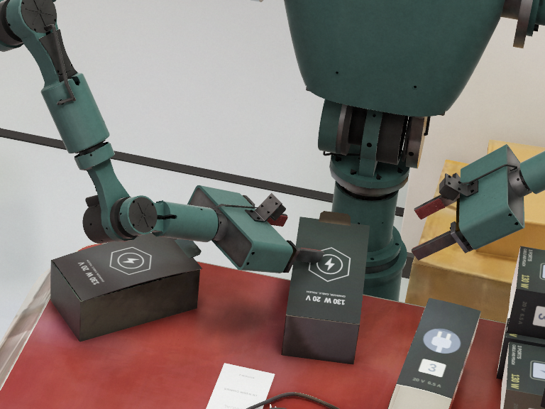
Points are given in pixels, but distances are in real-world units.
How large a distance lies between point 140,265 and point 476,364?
19.17 inches

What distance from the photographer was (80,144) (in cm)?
210.5

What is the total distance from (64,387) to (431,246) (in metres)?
0.522

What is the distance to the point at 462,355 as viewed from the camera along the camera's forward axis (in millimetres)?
2142

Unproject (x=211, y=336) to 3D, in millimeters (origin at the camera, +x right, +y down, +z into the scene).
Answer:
(-85, 184, 2286)

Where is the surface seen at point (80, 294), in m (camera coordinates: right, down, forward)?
(-0.260, 0.121, 2.225)

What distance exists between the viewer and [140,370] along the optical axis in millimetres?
2217

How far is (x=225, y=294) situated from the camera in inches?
93.18

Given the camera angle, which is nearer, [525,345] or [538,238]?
[525,345]

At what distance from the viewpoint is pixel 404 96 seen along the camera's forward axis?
2372mm

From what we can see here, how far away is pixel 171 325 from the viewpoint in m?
2.299

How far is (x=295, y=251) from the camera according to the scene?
222.2 cm

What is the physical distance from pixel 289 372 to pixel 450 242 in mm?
284

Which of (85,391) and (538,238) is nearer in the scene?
(85,391)

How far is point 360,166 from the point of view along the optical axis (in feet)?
8.228

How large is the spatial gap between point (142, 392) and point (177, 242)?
0.252 meters

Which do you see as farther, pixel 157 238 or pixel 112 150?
pixel 157 238
